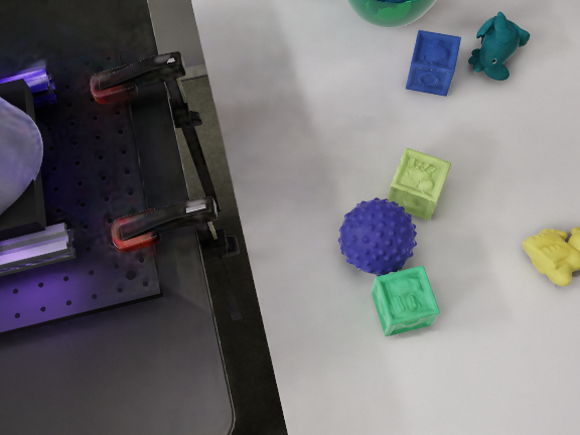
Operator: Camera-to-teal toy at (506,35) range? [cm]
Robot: 82.5 cm
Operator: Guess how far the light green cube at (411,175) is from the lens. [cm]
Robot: 74.7 cm
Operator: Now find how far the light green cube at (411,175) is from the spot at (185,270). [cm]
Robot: 27.8 cm
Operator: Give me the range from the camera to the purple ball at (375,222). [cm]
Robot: 69.1 cm
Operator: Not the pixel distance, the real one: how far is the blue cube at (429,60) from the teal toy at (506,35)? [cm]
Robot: 10.6 cm
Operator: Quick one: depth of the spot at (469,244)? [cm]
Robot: 76.6 cm
